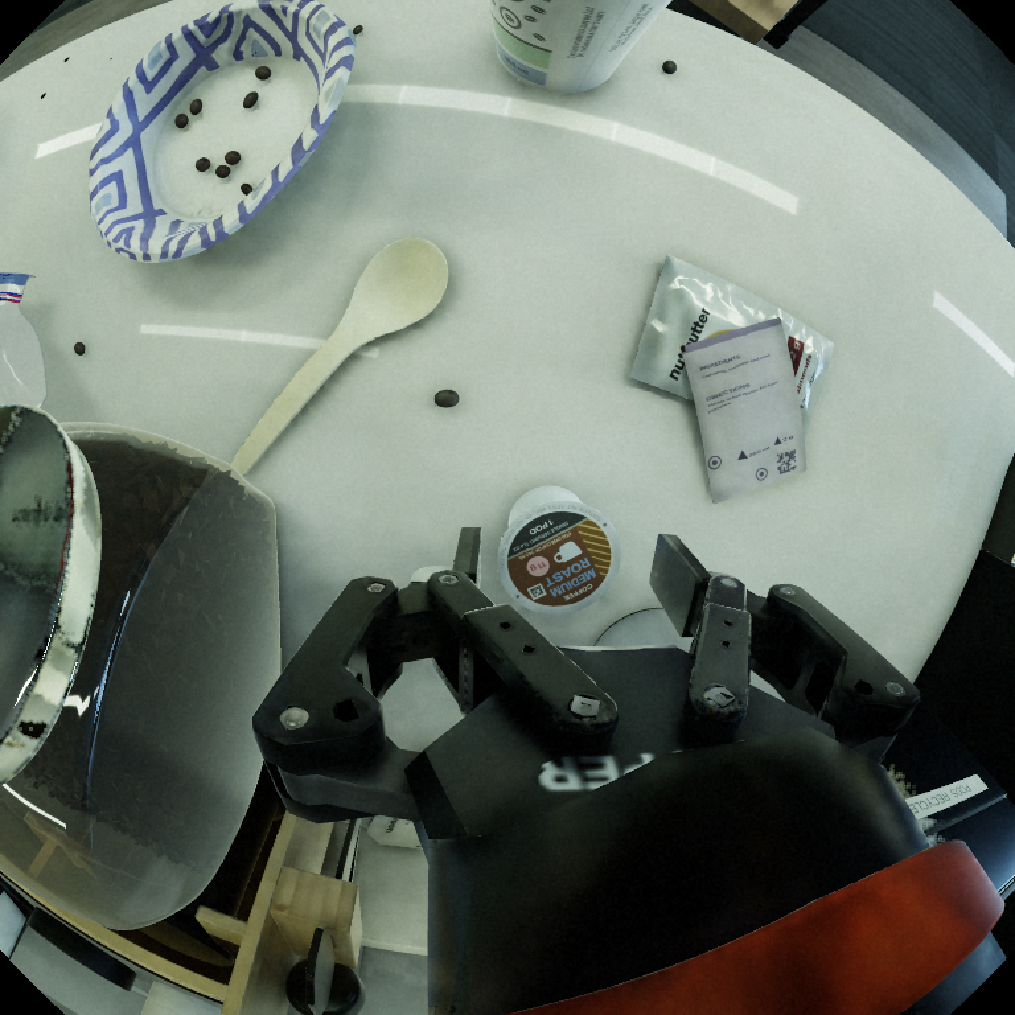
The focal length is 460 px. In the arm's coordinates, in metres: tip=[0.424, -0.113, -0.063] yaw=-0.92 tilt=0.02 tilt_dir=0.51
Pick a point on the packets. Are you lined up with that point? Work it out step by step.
Packets: at (728, 307)
Where the gripper would land: (563, 541)
Error right in the picture ≈ 0.078 m
Error up in the picture ≈ 0.104 m
Picture right, in the arm's axes = (cos(yaw), sin(yaw)) = (cos(-0.92), sin(-0.92)) = (0.606, -0.796)
Picture up, in the arm's axes = (-sin(yaw), cos(yaw)) = (0.796, 0.606)
Move = error right × picture right + error up × picture up = 0.078 × (0.606, -0.796) + 0.104 × (0.796, 0.606) = (0.130, 0.001) m
Goal = tip + move = (0.424, -0.113) + (0.130, 0.001) = (0.554, -0.112) m
Length of the move = √(0.130² + 0.001²) = 0.130 m
Lined up (within 0.02 m)? 0.130 ≥ 0.02, so no
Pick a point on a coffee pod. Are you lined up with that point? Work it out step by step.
Coffee pod: at (550, 554)
Where the gripper would land: (563, 541)
Error right in the picture ≈ -0.004 m
Error up in the picture ≈ -0.006 m
Picture right, in the arm's axes = (cos(yaw), sin(yaw)) = (cos(-0.92), sin(-0.92)) = (0.606, -0.796)
Picture up, in the arm's axes = (-sin(yaw), cos(yaw)) = (0.796, 0.606)
Move = error right × picture right + error up × picture up = -0.004 × (0.606, -0.796) + (-0.006) × (0.796, 0.606) = (-0.007, 0.000) m
Goal = tip + move = (0.424, -0.113) + (-0.007, 0.000) = (0.417, -0.113) m
Length of the move = √((-0.007)² + 0.000²) = 0.007 m
Lined up (within 0.02 m)? 0.007 < 0.02, so yes
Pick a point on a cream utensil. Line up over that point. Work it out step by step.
Cream utensil: at (409, 294)
Where the gripper would land: (563, 541)
Error right in the picture ≈ -0.070 m
Error up in the picture ≈ 0.096 m
Picture right, in the arm's axes = (cos(yaw), sin(yaw)) = (cos(-0.92), sin(-0.92)) = (0.606, -0.796)
Picture up, in the arm's axes = (-sin(yaw), cos(yaw)) = (0.796, 0.606)
Move = error right × picture right + error up × picture up = -0.070 × (0.606, -0.796) + 0.096 × (0.796, 0.606) = (0.034, 0.114) m
Goal = tip + move = (0.424, -0.113) + (0.034, 0.114) = (0.458, 0.001) m
Length of the move = √(0.034² + 0.114²) = 0.119 m
Lined up before moving (within 0.02 m)? 0.119 ≥ 0.02, so no
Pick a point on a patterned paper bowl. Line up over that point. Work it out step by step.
Patterned paper bowl: at (152, 183)
Where the gripper would land: (563, 541)
Error right in the picture ≈ -0.221 m
Error up in the picture ≈ 0.174 m
Picture right, in the arm's axes = (cos(yaw), sin(yaw)) = (cos(-0.92), sin(-0.92)) = (0.606, -0.796)
Picture up, in the arm's axes = (-sin(yaw), cos(yaw)) = (0.796, 0.606)
Move = error right × picture right + error up × picture up = -0.221 × (0.606, -0.796) + 0.174 × (0.796, 0.606) = (0.005, 0.281) m
Goal = tip + move = (0.424, -0.113) + (0.005, 0.281) = (0.429, 0.168) m
Length of the move = √(0.005² + 0.281²) = 0.281 m
Lined up before moving (within 0.02 m)? 0.281 ≥ 0.02, so no
